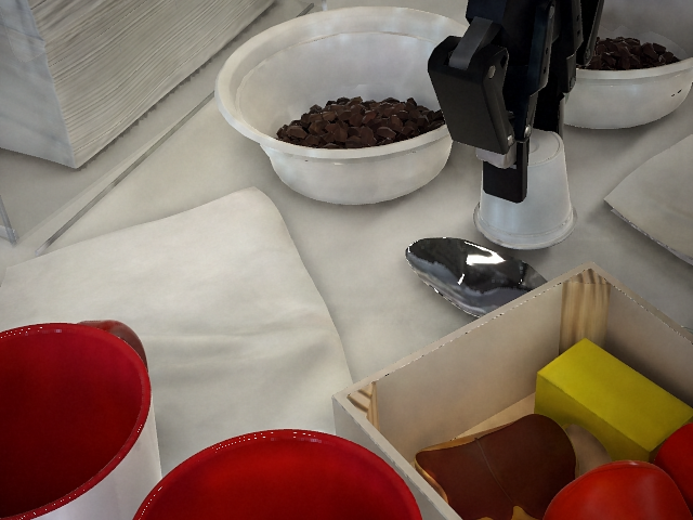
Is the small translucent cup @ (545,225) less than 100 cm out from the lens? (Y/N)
Y.

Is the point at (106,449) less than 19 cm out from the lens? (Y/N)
N.

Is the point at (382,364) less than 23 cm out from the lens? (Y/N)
N.

